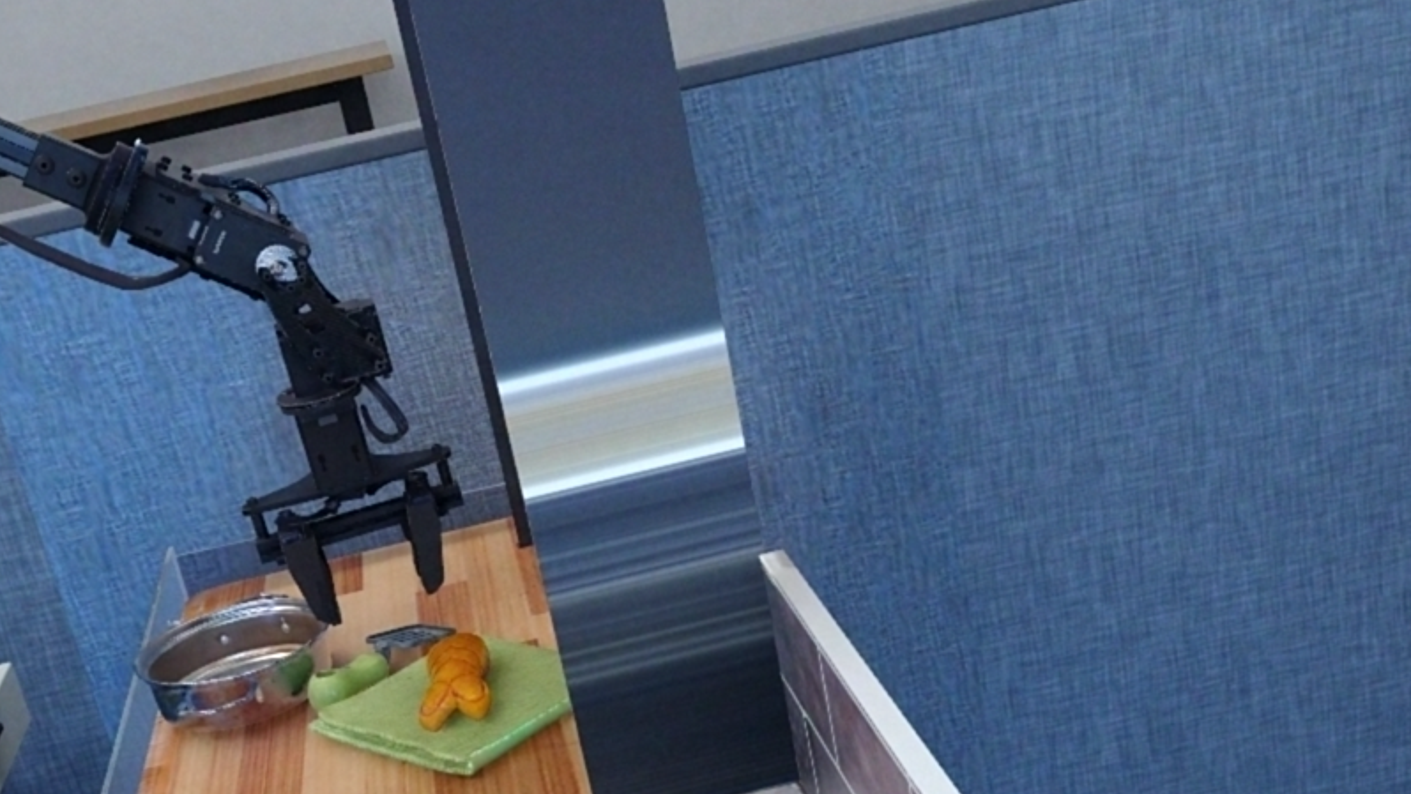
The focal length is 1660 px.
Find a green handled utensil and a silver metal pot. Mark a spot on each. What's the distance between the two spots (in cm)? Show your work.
Green handled utensil: at (377, 665), depth ~ 83.5 cm
Silver metal pot: at (255, 649), depth ~ 90.2 cm
Difference in the image plane ~ 7.4 cm
Depth difference = 90.2 - 83.5 = 6.7 cm
Straight-line distance = sqrt(difference in the image plane**2 + depth difference**2) = sqrt(7.4**2 + 6.7**2) = 10.0 cm
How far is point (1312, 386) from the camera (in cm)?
115.0
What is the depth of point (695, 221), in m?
0.592
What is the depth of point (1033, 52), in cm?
105.5
